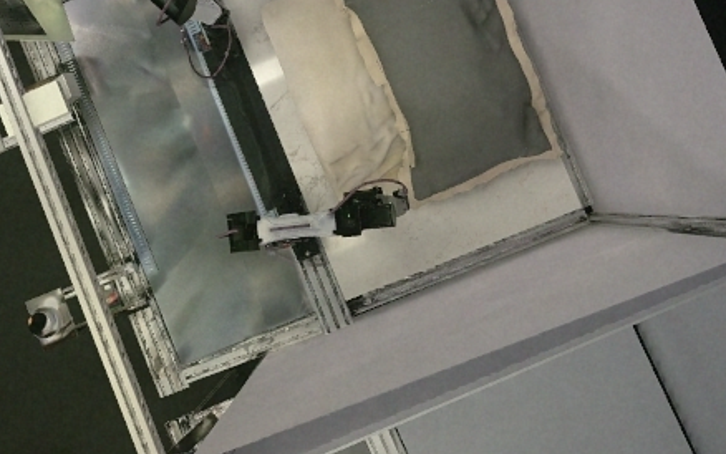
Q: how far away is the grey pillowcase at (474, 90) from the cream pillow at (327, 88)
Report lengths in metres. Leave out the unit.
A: 0.39
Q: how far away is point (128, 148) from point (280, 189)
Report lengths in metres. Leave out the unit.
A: 0.46
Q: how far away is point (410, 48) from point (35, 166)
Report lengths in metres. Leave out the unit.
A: 1.07
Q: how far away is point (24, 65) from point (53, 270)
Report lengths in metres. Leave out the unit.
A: 0.83
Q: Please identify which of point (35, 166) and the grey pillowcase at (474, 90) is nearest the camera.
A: point (35, 166)
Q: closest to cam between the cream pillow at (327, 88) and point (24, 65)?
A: cream pillow at (327, 88)
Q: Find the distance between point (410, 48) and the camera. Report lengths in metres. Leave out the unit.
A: 1.92
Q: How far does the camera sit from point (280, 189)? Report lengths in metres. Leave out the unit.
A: 2.13
